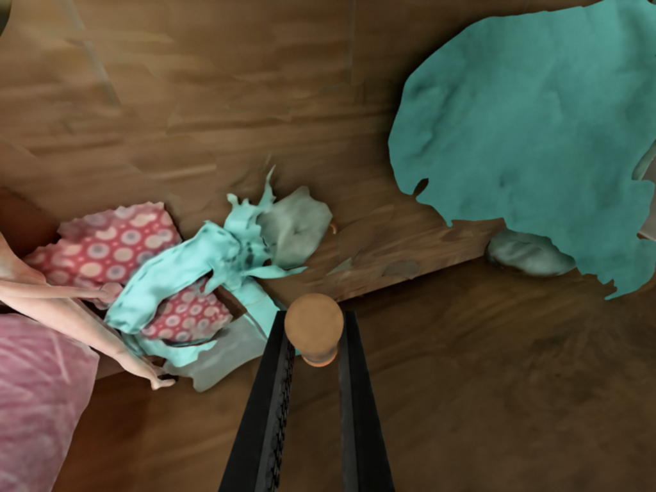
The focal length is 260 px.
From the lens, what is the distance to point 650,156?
0.828ft

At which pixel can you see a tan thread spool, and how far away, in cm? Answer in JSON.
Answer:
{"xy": [319, 335], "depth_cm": 8.8}

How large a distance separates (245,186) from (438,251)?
248 millimetres

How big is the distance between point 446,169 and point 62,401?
12.28 inches

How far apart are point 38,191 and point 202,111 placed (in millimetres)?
96

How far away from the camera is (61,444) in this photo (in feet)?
0.535

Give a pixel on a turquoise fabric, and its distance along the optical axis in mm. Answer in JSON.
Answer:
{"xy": [516, 93], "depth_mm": 187}

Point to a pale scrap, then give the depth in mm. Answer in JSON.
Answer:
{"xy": [298, 219], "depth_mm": 187}

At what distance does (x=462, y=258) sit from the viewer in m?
0.359

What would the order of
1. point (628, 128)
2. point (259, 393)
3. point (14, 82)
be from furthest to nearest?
point (628, 128)
point (14, 82)
point (259, 393)

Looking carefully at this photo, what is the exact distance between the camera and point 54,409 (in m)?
0.160

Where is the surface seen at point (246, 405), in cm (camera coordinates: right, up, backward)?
(-2.5, -4.9, -7.9)

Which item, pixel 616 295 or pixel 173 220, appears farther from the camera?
pixel 616 295

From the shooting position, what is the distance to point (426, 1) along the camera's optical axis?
0.147 meters

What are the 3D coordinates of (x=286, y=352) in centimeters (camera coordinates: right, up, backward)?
(-1.6, -4.0, -9.7)

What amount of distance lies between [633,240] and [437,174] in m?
0.284

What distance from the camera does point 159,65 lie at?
0.405 feet

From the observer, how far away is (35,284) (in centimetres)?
14.0

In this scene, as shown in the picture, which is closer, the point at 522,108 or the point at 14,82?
the point at 14,82

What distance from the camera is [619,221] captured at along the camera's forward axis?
284 millimetres
